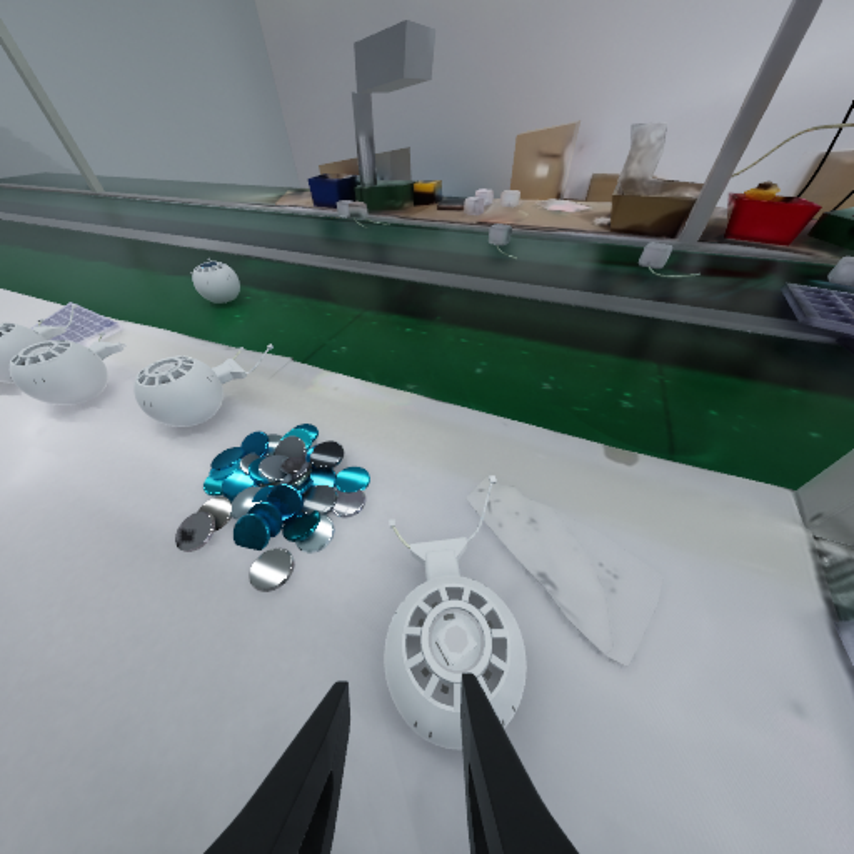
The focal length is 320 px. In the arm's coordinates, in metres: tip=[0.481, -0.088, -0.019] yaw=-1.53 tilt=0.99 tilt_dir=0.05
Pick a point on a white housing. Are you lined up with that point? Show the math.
White housing: pixel (84, 381)
Going straight down, the gripper lands at: (416, 715)
Offset right in the picture ≈ -0.330 m
Offset up in the picture ≈ 0.247 m
Picture right, in the arm's axes = (cos(yaw), sin(yaw)) = (cos(-1.53), sin(-1.53)) = (0.041, -0.999)
Picture up, in the arm's axes = (-sin(yaw), cos(yaw)) = (0.999, 0.041)
Move = offset right × picture right + offset up × picture up = -0.330 × (0.041, -0.999) + 0.247 × (0.999, 0.041) = (0.233, 0.340) m
Goal = tip + move = (0.481, -0.088) + (0.233, 0.340) = (0.714, 0.252) m
Length of the move = √(0.233² + 0.340²) = 0.412 m
Lined up (within 0.02 m)? 0.412 ≥ 0.02, so no
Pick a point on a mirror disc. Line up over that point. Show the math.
Mirror disc: pixel (346, 476)
Going straight down, the gripper lands at: (416, 715)
Offset right in the picture ≈ -0.060 m
Offset up in the picture ≈ 0.145 m
Picture right, in the arm's axes = (cos(yaw), sin(yaw)) = (cos(-1.53), sin(-1.53)) = (0.041, -0.999)
Picture up, in the arm's axes = (-sin(yaw), cos(yaw)) = (0.999, 0.041)
Move = offset right × picture right + offset up × picture up = -0.060 × (0.041, -0.999) + 0.145 × (0.999, 0.041) = (0.142, 0.066) m
Goal = tip + move = (0.481, -0.088) + (0.142, 0.066) = (0.623, -0.022) m
Length of the move = √(0.142² + 0.066²) = 0.157 m
Lined up to begin with (within 0.02 m)? 0.157 ≥ 0.02, so no
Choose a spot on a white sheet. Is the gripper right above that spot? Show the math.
White sheet: pixel (571, 574)
Going straight down, the gripper lands at: (416, 715)
Offset right in the picture ≈ 0.094 m
Offset up in the picture ≈ 0.067 m
Picture right, in the arm's axes = (cos(yaw), sin(yaw)) = (cos(-1.53), sin(-1.53)) = (0.041, -0.999)
Picture up, in the arm's axes = (-sin(yaw), cos(yaw)) = (0.999, 0.041)
Move = offset right × picture right + offset up × picture up = 0.094 × (0.041, -0.999) + 0.067 × (0.999, 0.041) = (0.071, -0.091) m
Goal = tip + move = (0.481, -0.088) + (0.071, -0.091) = (0.552, -0.179) m
Length of the move = √(0.071² + (-0.091)²) = 0.115 m
Lined up (within 0.02 m)? 0.115 ≥ 0.02, so no
